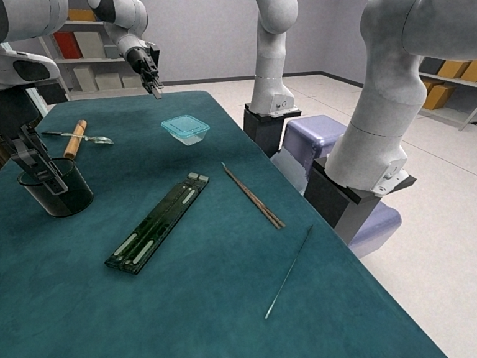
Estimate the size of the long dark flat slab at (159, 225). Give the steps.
Physical span: about 26.1 cm
Opposite edges: (119, 270), (204, 176)
Span in the image = sqrt((204 - 119)^2 + (270 - 176)^2) = 127 px
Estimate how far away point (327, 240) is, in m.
0.387
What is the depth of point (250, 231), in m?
0.396
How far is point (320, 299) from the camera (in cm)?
30.5
